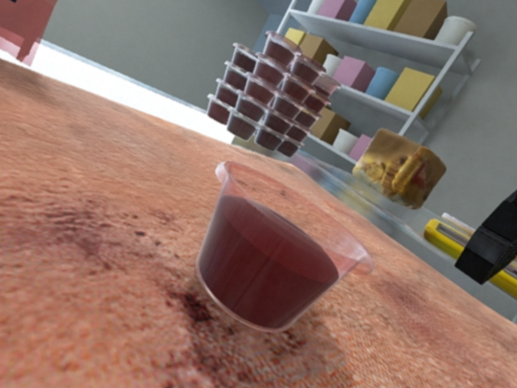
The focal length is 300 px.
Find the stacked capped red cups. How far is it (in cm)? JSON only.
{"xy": [247, 108], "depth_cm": 34.7}
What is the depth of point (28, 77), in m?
0.150
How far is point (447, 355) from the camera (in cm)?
10.7
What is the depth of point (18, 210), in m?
0.067
